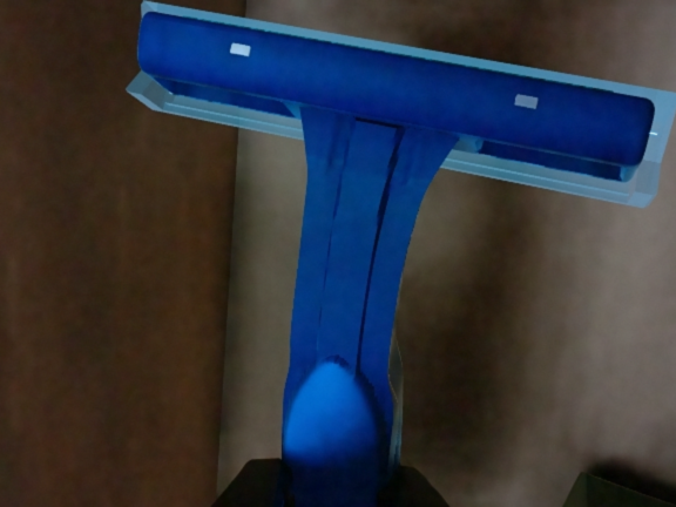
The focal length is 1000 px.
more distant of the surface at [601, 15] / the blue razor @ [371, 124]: the surface at [601, 15]
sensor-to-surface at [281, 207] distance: 18.6 cm
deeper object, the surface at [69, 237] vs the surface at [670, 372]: the surface at [670, 372]
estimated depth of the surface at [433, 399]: 18.9 cm
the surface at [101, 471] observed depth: 14.7 cm
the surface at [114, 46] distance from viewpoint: 13.0 cm
